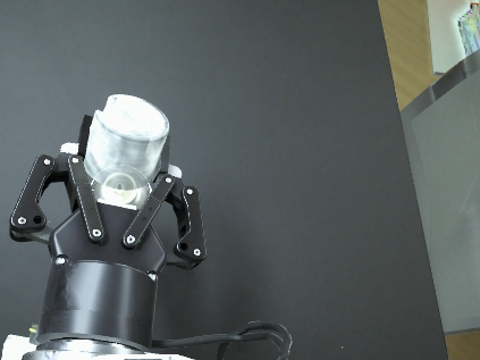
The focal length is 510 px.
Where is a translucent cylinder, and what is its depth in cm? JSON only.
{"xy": [144, 133], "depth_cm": 37.1}
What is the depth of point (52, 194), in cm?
64.1
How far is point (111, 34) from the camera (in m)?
0.738
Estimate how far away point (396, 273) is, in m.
0.632
